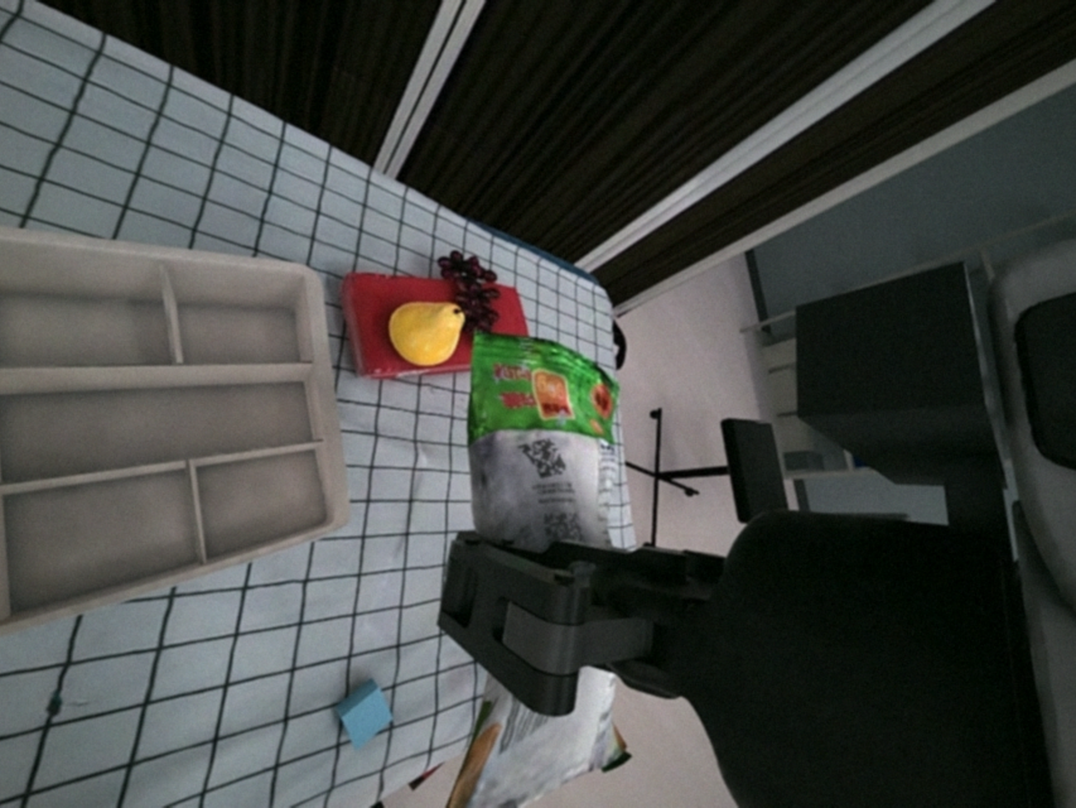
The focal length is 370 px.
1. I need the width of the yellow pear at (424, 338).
0.076m
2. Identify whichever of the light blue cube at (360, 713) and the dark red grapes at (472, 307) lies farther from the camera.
the dark red grapes
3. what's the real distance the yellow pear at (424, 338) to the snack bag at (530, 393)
0.241m
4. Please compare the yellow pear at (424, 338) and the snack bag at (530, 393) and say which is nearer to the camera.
the snack bag
